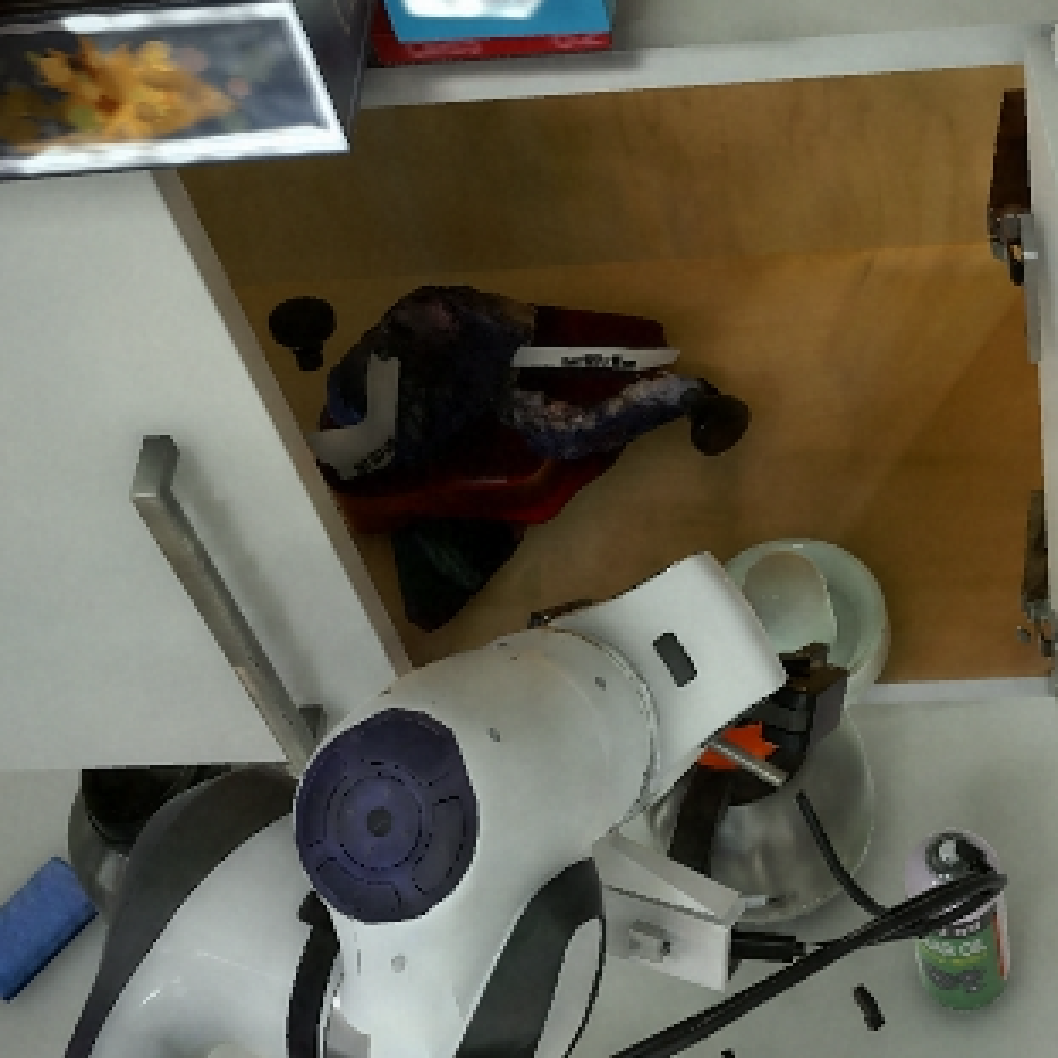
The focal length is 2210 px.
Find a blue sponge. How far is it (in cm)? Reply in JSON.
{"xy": [15, 944], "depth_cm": 160.9}
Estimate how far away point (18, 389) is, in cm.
90.8
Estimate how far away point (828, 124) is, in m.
1.227
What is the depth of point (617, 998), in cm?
155.8
